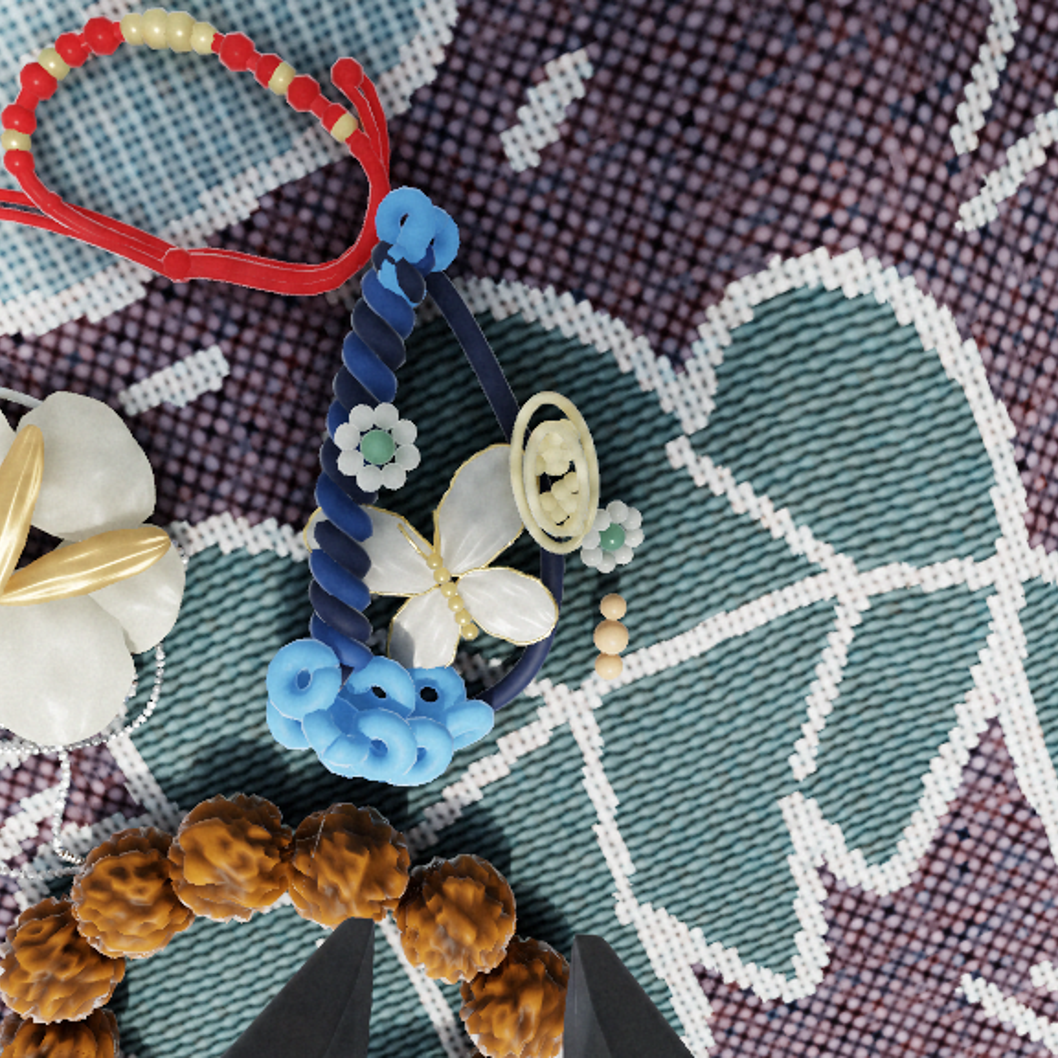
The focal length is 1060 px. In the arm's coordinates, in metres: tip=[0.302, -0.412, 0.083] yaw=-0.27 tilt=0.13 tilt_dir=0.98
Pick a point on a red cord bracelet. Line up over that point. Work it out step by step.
Red cord bracelet: at (111, 237)
Where the gripper would land: (465, 724)
Error right in the picture ≈ -0.059 m
Error up in the picture ≈ 0.075 m
Picture right, in the arm's axes = (cos(yaw), sin(yaw)) = (cos(-0.27), sin(-0.27)) = (0.964, -0.267)
Picture up, in the arm's axes = (-sin(yaw), cos(yaw)) = (0.267, 0.964)
Move = error right × picture right + error up × picture up = -0.059 × (0.964, -0.267) + 0.075 × (0.267, 0.964) = (-0.037, 0.088) m
New position = tip + move = (0.302, -0.412) + (-0.037, 0.088) = (0.265, -0.324) m
Length of the move = √((-0.037)² + 0.088²) = 0.095 m
Lined up already (within 0.02 m)? 0.095 ≥ 0.02, so no
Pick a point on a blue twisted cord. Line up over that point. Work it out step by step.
Blue twisted cord: at (366, 742)
Where the gripper would land: (465, 724)
Error right in the picture ≈ -0.015 m
Error up in the picture ≈ 0.003 m
Picture right, in the arm's axes = (cos(yaw), sin(yaw)) = (cos(-0.27), sin(-0.27)) = (0.964, -0.267)
Picture up, in the arm's axes = (-sin(yaw), cos(yaw)) = (0.267, 0.964)
Move = error right × picture right + error up × picture up = -0.015 × (0.964, -0.267) + 0.003 × (0.267, 0.964) = (-0.014, 0.007) m
New position = tip + move = (0.302, -0.412) + (-0.014, 0.007) = (0.288, -0.405) m
Length of the move = √((-0.014)² + 0.007²) = 0.016 m
Lined up already (within 0.02 m)? 0.016 < 0.02, so yes
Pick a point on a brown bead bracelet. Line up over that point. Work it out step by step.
Brown bead bracelet: at (48, 948)
Where the gripper would land: (465, 724)
Error right in the picture ≈ -0.066 m
Error up in the picture ≈ -0.038 m
Picture right, in the arm's axes = (cos(yaw), sin(yaw)) = (cos(-0.27), sin(-0.27)) = (0.964, -0.267)
Picture up, in the arm's axes = (-sin(yaw), cos(yaw)) = (0.267, 0.964)
Move = error right × picture right + error up × picture up = -0.066 × (0.964, -0.267) + (-0.038) × (0.267, 0.964) = (-0.074, -0.019) m
New position = tip + move = (0.302, -0.412) + (-0.074, -0.019) = (0.228, -0.431) m
Length of the move = √((-0.074)² + (-0.019)²) = 0.076 m
Lined up already (within 0.02 m)? 0.076 ≥ 0.02, so no
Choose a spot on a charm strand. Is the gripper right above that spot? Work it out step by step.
Charm strand: at (559, 445)
Where the gripper would land: (465, 724)
Error right in the picture ≈ 0.010 m
Error up in the picture ≈ 0.049 m
Picture right, in the arm's axes = (cos(yaw), sin(yaw)) = (cos(-0.27), sin(-0.27)) = (0.964, -0.267)
Picture up, in the arm's axes = (-sin(yaw), cos(yaw)) = (0.267, 0.964)
Move = error right × picture right + error up × picture up = 0.010 × (0.964, -0.267) + 0.049 × (0.267, 0.964) = (0.023, 0.045) m
New position = tip + move = (0.302, -0.412) + (0.023, 0.045) = (0.325, -0.367) m
Length of the move = √(0.023² + 0.045²) = 0.051 m
Lined up (within 0.02 m)? 0.051 ≥ 0.02, so no
